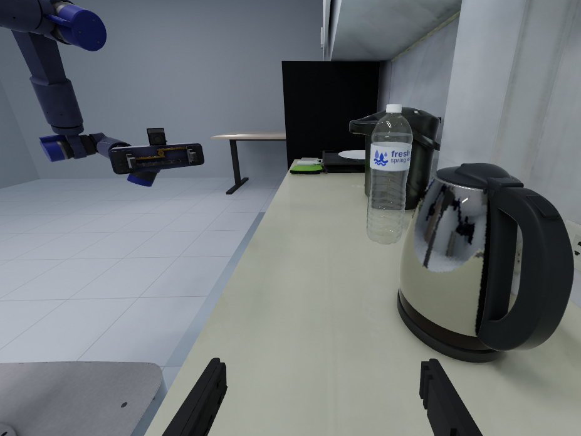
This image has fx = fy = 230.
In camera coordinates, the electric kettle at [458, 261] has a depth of 24.3 centimetres.
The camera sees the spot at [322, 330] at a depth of 36.3 centimetres.
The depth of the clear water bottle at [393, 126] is 41.2 centimetres.
